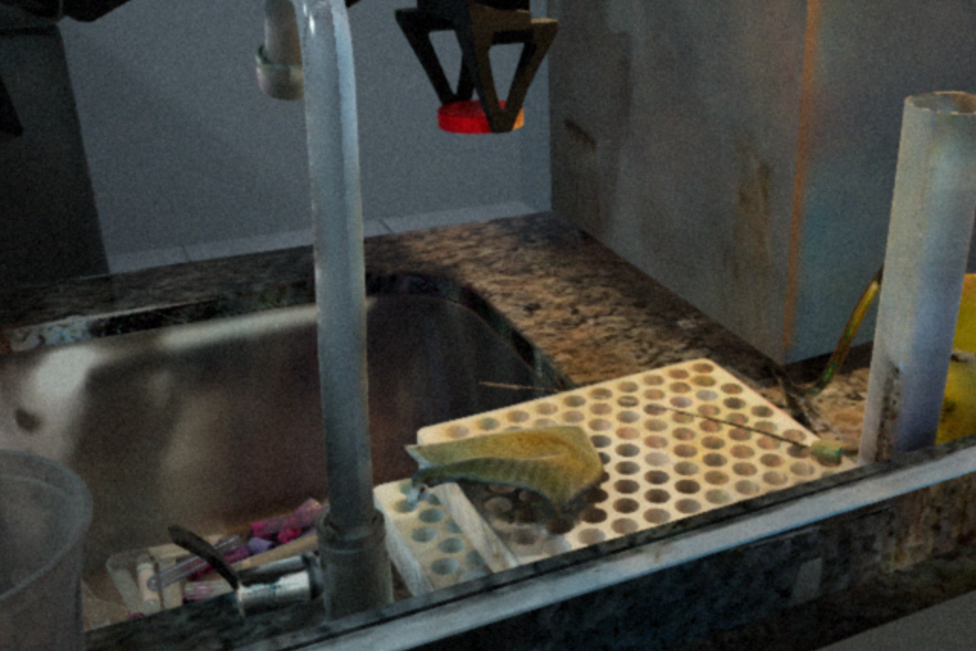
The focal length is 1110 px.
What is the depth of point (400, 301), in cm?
89.6
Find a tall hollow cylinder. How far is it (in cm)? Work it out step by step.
Position in the image: (941, 193)
Edges: (883, 275), (963, 285)
Size in pixels = √((963 - 883)² + (285 - 275)²) = 81 px
Physical size ≈ 3.7 cm
Distance = focal length · physical size / size in pixels = 1110 · 3.7 / 81 = 50.7 cm
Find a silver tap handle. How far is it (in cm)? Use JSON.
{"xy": [289, 589], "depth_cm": 45.4}
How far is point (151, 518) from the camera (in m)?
0.88
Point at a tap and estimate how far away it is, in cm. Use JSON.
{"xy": [316, 11], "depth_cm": 38.6}
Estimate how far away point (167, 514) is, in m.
0.88
